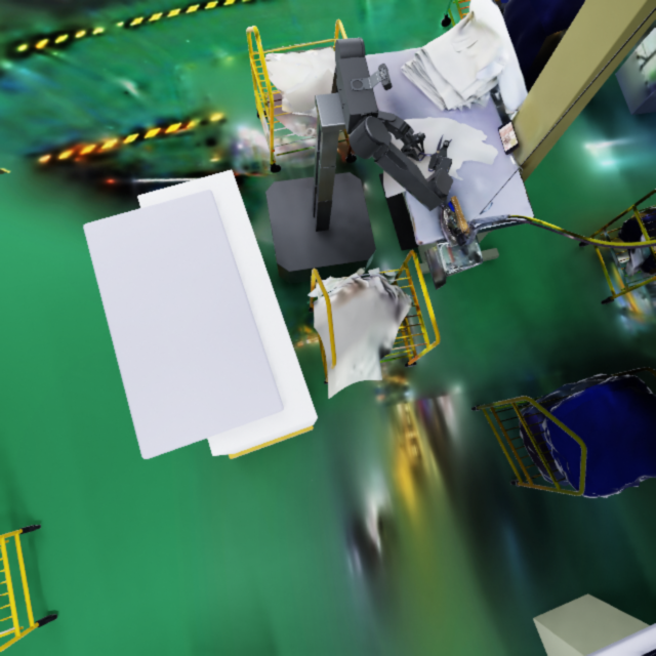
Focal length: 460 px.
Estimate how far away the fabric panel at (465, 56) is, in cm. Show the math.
Actual size ≈ 35.7 cm
Endpoints: (445, 32), (487, 82)
Size in pixels = √((487 - 445)² + (82 - 32)²) = 65 px
Distance = focal length × actual size / size in pixels = 460 × 35.7 / 65 = 252.6 cm
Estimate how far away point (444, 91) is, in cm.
237.7
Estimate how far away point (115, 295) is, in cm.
207.0
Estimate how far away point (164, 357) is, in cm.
201.3
